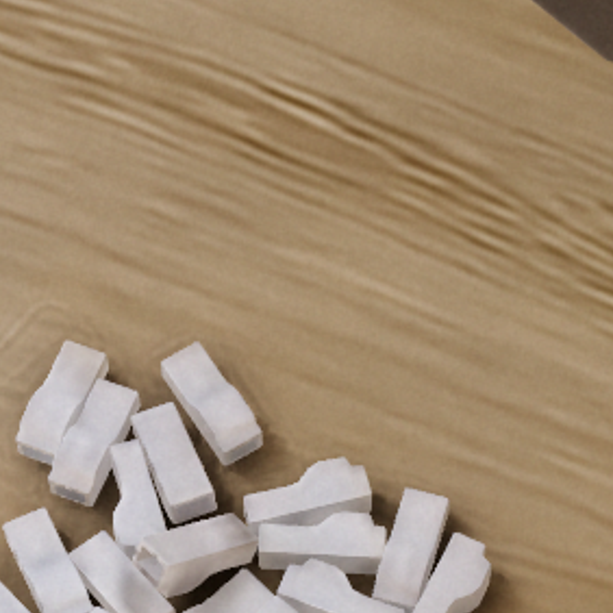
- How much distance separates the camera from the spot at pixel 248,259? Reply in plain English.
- Looks like 754 mm.
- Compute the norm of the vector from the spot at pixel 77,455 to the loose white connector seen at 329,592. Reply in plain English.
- Roughly 63 mm.
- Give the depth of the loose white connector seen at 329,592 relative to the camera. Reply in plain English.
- About 703 mm.
